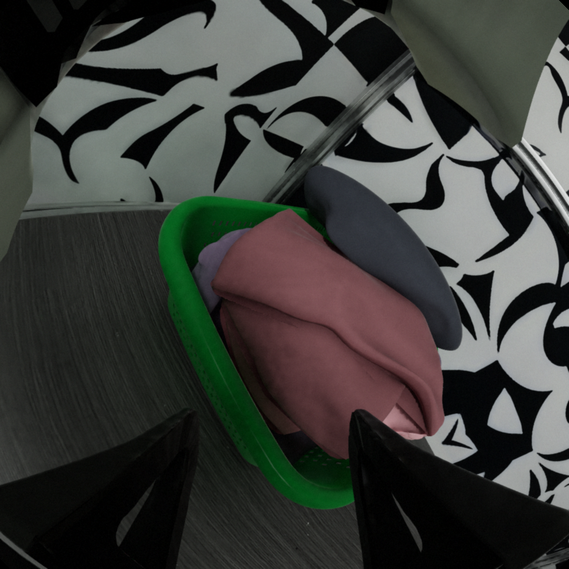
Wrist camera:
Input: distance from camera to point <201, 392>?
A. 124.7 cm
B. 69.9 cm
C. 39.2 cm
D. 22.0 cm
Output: D
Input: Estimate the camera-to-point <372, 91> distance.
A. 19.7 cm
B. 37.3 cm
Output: B
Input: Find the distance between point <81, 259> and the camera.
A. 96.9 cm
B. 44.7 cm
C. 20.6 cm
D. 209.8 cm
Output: C
